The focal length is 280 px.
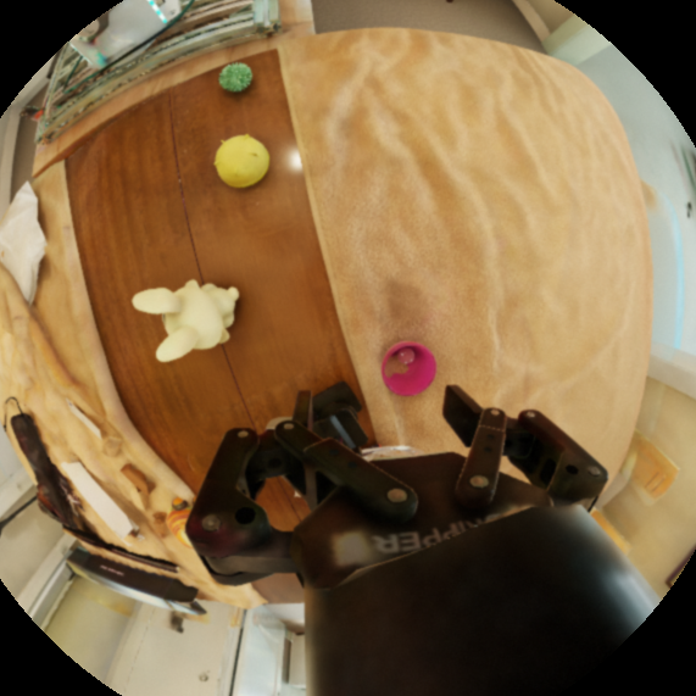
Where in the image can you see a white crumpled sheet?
[39,240]

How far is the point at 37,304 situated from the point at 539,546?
59.1 centimetres

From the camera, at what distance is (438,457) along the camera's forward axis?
0.093 metres

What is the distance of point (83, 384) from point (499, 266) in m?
0.596

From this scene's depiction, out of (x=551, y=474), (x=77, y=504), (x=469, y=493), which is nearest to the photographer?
(x=469, y=493)

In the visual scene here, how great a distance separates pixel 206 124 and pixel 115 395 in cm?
38.2

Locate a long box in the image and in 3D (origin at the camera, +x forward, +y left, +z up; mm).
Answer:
(177, 596), at (389, 395, -587)

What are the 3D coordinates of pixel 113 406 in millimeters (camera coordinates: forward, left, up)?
(298, 332, -84)

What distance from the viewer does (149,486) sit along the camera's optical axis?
0.334 meters

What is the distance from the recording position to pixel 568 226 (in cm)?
28.3

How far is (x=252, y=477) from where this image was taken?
103mm

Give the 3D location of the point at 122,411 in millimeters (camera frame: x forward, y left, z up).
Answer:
(312, 328, -93)

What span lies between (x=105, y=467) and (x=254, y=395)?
1.131 ft

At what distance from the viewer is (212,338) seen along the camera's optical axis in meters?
0.225

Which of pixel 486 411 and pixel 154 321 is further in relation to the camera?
pixel 154 321

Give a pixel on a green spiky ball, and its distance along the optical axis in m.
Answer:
(238,82), 0.197 m

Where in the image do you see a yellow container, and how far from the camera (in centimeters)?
(235, 157), 22.0 centimeters

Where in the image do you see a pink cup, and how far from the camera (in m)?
(422, 372), 0.313 m

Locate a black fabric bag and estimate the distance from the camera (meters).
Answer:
(62,499), 0.316 meters

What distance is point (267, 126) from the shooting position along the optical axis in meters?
0.241

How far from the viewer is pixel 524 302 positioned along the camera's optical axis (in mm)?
314

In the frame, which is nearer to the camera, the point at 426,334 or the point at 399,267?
the point at 399,267

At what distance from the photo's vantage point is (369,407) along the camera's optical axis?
335 millimetres
